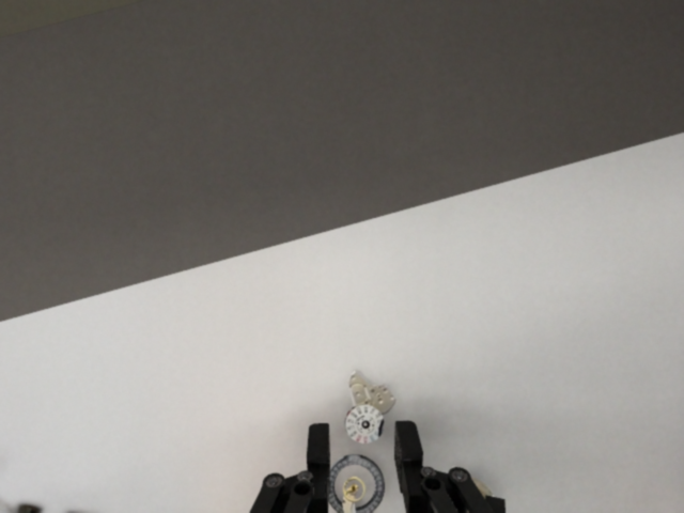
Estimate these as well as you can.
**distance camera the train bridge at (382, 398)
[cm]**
approx. 19.3 cm

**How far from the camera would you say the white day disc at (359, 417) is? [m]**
approx. 0.191 m

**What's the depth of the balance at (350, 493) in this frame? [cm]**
approx. 18.7 cm

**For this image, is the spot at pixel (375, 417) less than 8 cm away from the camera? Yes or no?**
no

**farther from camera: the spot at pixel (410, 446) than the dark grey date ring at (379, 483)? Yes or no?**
no

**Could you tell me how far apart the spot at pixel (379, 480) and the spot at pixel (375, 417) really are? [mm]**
approx. 27 mm

